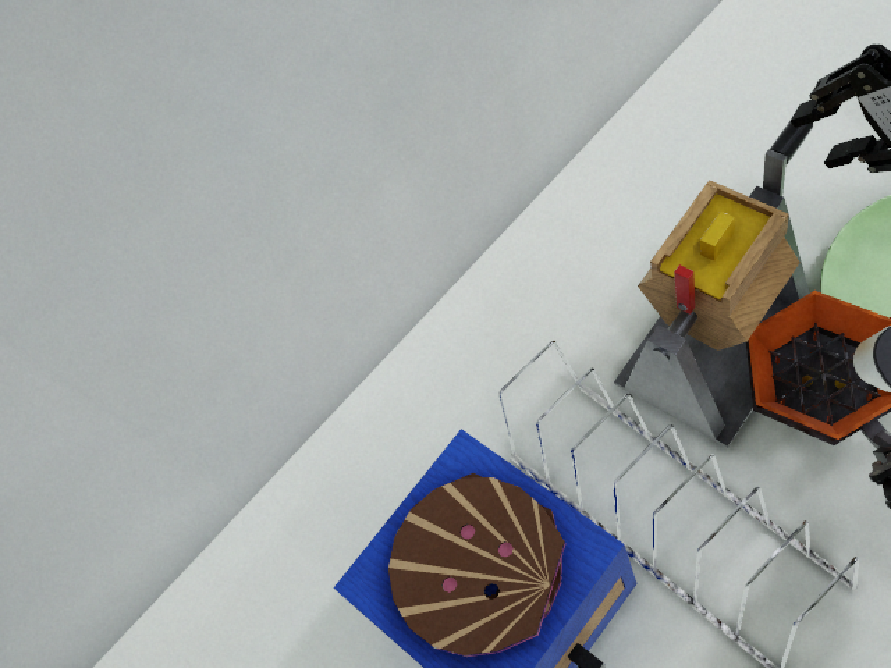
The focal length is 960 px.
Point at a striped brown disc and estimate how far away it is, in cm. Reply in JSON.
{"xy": [522, 585], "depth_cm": 60.5}
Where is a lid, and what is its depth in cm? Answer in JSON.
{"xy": [712, 270], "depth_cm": 64.1}
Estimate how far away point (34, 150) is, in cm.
49.9
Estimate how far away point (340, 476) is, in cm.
81.6
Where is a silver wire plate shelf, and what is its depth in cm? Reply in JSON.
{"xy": [635, 555], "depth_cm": 72.0}
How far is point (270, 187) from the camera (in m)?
0.639
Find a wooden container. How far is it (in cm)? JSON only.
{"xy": [706, 340], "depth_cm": 69.8}
